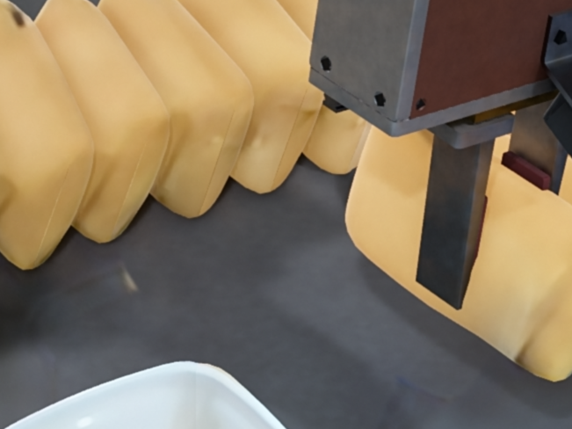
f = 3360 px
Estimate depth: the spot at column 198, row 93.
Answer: The depth is 1.32 m.
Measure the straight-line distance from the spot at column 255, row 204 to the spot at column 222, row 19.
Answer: ~0.08 m
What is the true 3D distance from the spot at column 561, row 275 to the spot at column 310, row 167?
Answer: It's about 0.25 m.
